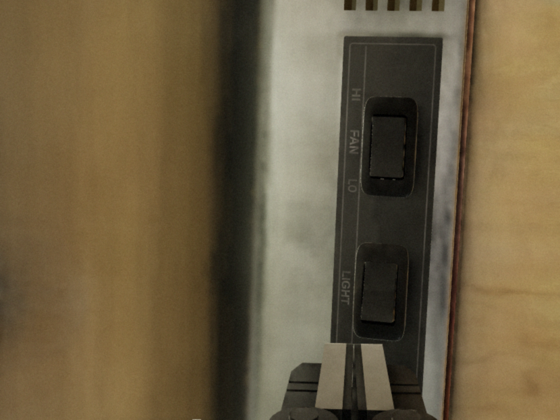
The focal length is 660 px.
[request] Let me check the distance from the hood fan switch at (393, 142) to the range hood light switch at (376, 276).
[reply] About 1.6 inches
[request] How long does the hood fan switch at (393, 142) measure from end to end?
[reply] About 0.7 inches
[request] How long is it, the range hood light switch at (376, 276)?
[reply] About 0.7 inches
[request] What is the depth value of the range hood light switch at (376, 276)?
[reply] About 8.0 inches
